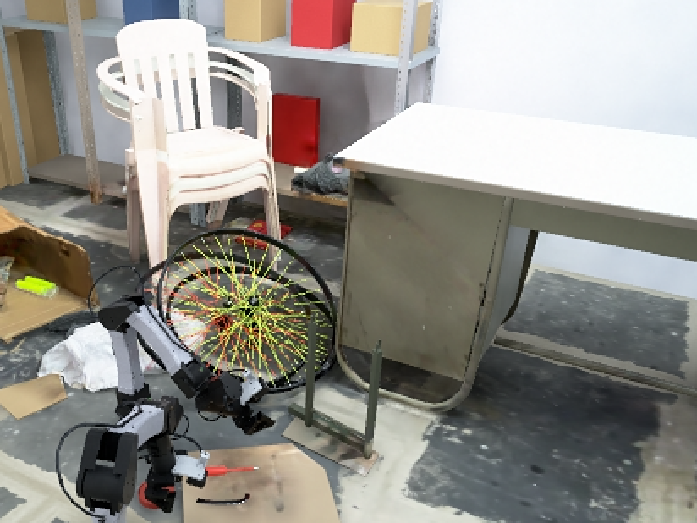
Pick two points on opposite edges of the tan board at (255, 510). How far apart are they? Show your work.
Actual span: about 36.5 cm
Opposite edges: (184, 518), (334, 503)
Apparent span = sqrt((334 - 184)^2 + (518 - 503)^2) = 151 px
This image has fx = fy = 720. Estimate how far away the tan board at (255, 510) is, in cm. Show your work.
Distance = focal length * actual span / apparent span = 720 * 36.5 / 151 = 174.0 cm
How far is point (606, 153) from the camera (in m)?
1.83
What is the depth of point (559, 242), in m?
2.82
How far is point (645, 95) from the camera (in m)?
2.45
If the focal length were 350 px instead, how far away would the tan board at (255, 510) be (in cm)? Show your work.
Distance = focal length * actual span / apparent span = 350 * 36.5 / 151 = 84.6 cm
